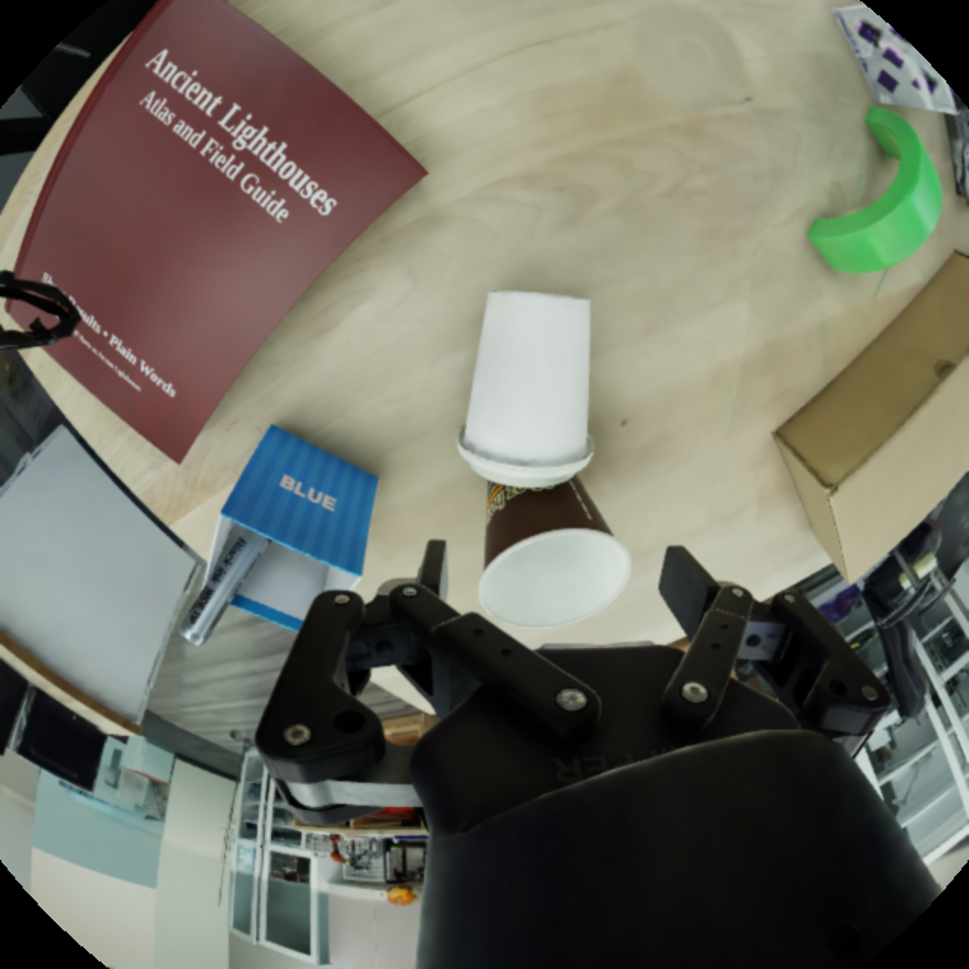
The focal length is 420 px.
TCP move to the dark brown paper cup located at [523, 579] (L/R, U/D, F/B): left by 0.1 inches, down by 2.6 inches and forward by 3.7 inches
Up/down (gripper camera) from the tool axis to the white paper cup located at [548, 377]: up
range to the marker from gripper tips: 8.4 inches
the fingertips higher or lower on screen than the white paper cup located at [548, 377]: lower
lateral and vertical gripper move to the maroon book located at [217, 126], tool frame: left by 6.1 inches and up by 8.0 inches
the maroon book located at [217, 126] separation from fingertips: 10.1 inches
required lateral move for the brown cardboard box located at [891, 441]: right
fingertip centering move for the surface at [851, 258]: right by 8.7 inches and up by 6.8 inches
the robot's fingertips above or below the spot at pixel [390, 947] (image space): above
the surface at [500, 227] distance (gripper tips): 6.9 inches
